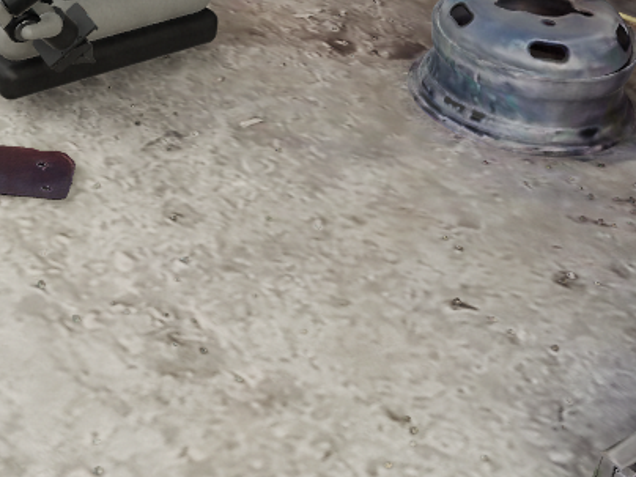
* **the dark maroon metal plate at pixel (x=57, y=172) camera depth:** 2.58 m
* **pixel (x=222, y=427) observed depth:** 2.13 m
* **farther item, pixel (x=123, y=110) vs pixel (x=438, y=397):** pixel (x=123, y=110)
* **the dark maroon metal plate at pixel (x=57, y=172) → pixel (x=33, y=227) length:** 0.16 m
